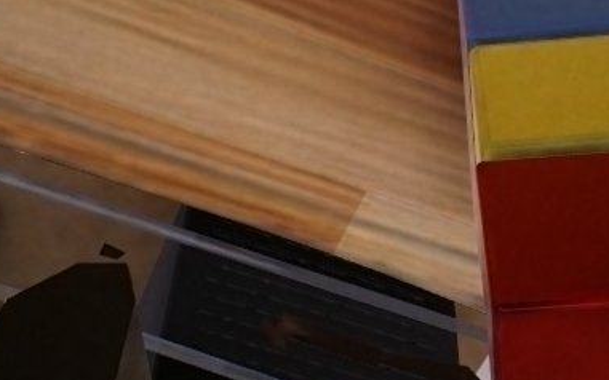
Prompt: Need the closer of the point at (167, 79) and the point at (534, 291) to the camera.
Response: The point at (534, 291)

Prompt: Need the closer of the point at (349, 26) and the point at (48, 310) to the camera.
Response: The point at (48, 310)

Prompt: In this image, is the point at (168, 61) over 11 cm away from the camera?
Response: Yes

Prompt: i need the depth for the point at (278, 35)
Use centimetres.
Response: ~22 cm

